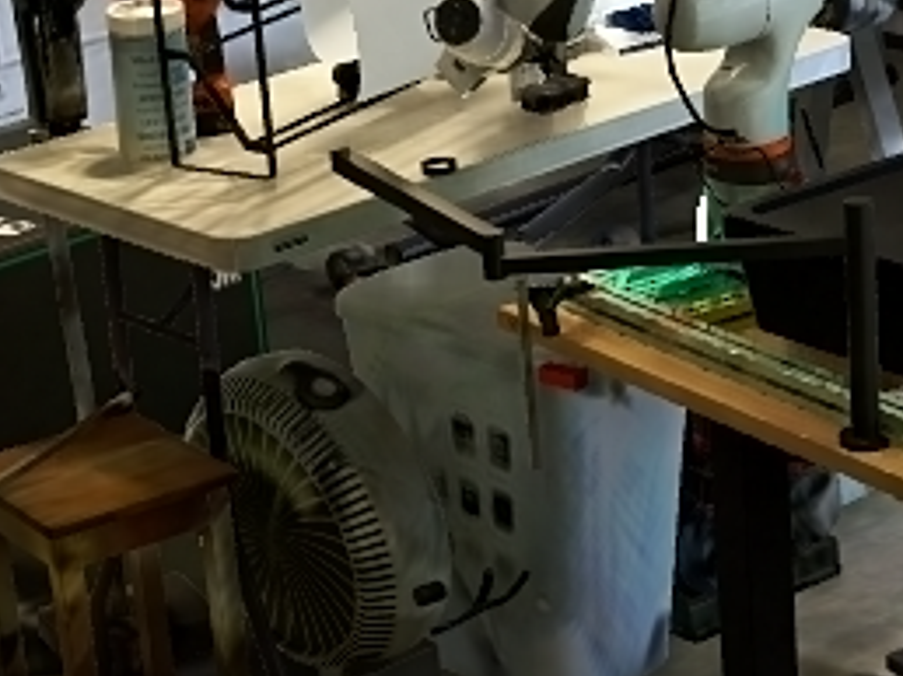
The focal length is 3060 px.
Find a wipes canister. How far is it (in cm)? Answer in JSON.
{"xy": [145, 99], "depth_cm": 429.0}
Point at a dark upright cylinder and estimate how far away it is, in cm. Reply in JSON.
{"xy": [50, 106], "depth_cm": 449.3}
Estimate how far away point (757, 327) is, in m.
3.768
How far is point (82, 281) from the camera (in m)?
5.259
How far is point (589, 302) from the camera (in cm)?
392.8
